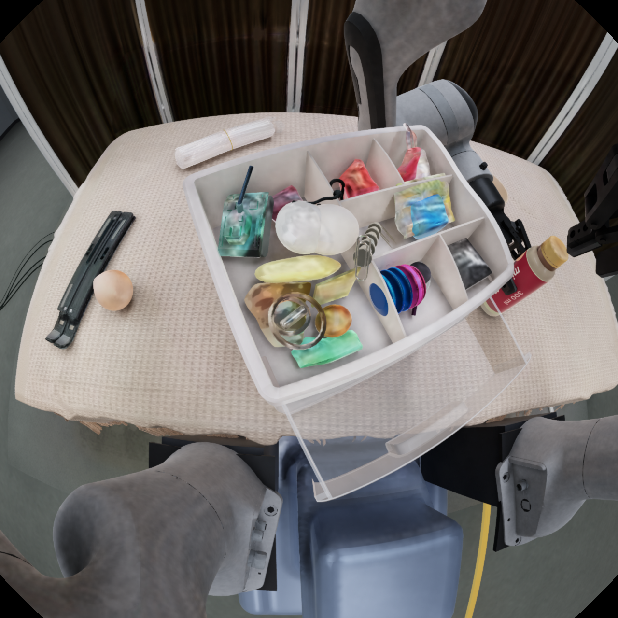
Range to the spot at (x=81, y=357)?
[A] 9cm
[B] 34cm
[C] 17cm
B
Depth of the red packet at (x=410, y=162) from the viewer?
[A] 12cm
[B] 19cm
B
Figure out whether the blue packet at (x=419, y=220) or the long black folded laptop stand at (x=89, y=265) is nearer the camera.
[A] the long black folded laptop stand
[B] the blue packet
B
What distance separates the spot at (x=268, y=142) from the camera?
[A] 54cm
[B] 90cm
A
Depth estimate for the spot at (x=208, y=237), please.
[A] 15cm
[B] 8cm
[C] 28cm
A
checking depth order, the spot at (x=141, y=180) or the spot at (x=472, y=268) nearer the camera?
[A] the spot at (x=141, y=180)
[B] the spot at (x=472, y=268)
B
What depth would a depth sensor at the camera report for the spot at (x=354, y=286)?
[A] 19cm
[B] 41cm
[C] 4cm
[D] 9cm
A
